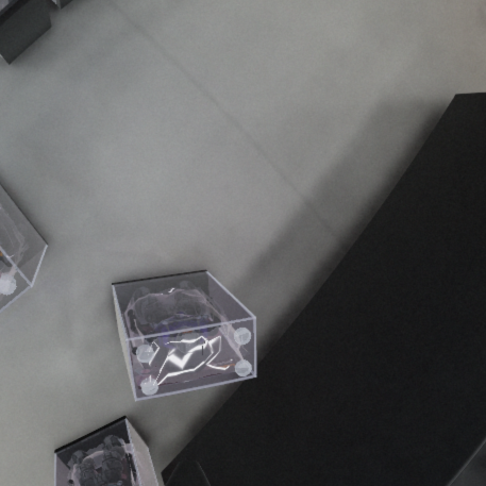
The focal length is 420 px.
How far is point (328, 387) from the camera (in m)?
0.285
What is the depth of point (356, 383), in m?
0.267
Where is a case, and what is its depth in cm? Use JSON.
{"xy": [179, 325], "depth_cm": 26.4}
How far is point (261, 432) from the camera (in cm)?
30.9
